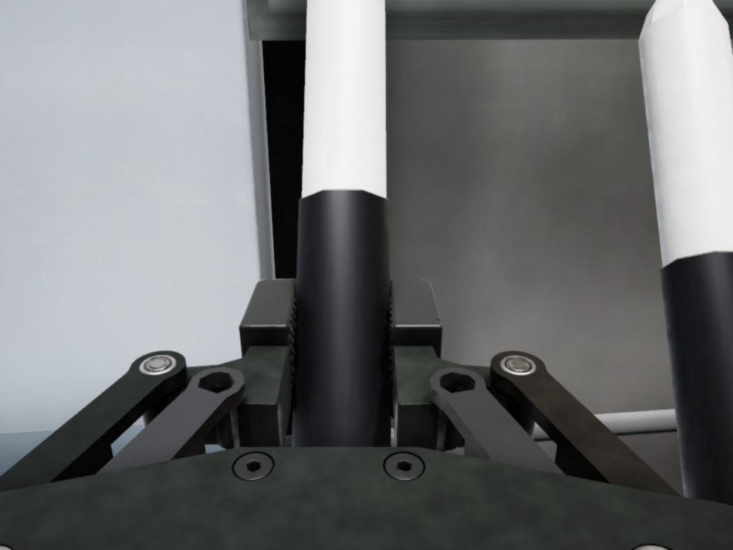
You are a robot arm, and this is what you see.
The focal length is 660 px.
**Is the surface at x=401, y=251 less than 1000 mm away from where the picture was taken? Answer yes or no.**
yes

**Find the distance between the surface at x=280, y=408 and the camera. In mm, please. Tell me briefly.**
94 mm.

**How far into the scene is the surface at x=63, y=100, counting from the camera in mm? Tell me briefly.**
Around 334 mm.

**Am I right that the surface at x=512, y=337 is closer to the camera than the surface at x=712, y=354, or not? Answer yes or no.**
no

